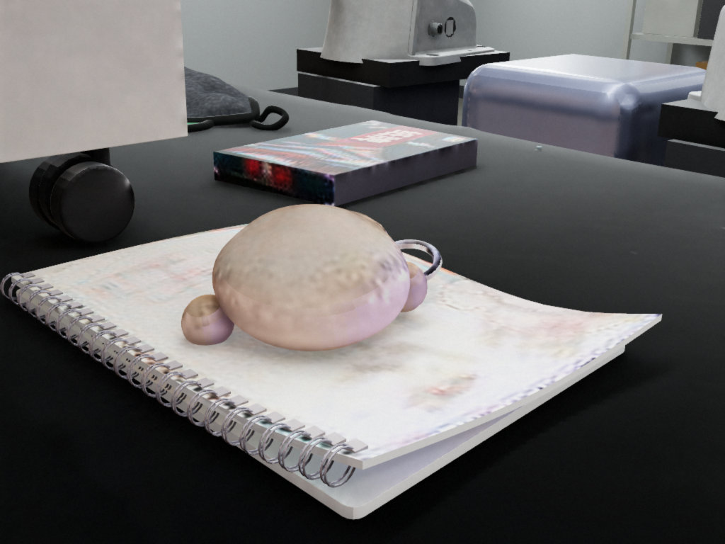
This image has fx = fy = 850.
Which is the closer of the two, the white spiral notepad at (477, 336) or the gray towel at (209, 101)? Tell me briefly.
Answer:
The white spiral notepad.
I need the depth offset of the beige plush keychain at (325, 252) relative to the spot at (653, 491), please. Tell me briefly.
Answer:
Close to 4.2 centimetres.
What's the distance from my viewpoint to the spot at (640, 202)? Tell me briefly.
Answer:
Approximately 50.7 centimetres.
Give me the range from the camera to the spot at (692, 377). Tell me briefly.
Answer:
29.5 centimetres from the camera.
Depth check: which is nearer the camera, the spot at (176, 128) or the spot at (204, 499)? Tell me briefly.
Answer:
It's the spot at (204, 499).
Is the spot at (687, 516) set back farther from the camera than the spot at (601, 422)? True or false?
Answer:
false
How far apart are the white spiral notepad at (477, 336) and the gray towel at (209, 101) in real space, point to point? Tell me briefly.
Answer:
Estimated: 47.0 centimetres.
